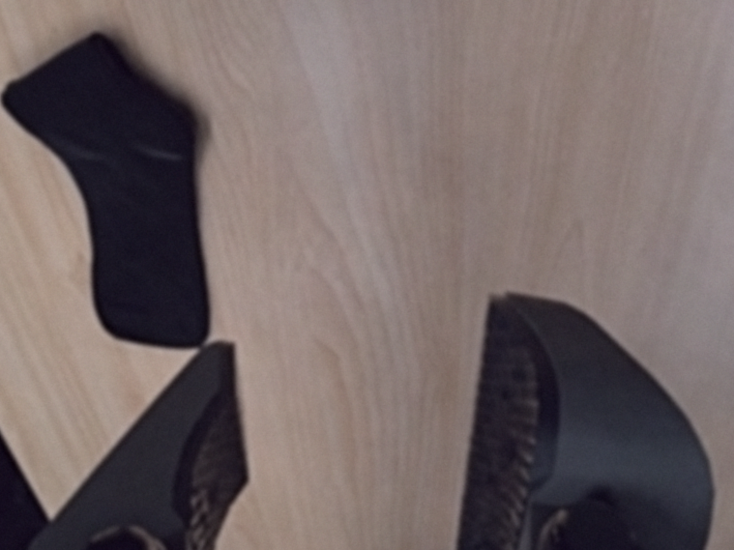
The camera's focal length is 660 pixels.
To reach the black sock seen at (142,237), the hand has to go left.
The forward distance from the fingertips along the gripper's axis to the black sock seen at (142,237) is 22 cm.
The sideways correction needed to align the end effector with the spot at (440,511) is 5 cm right.
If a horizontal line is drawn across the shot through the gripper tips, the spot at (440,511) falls below it.
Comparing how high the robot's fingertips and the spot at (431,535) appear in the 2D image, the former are higher.
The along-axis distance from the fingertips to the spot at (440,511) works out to 17 cm.
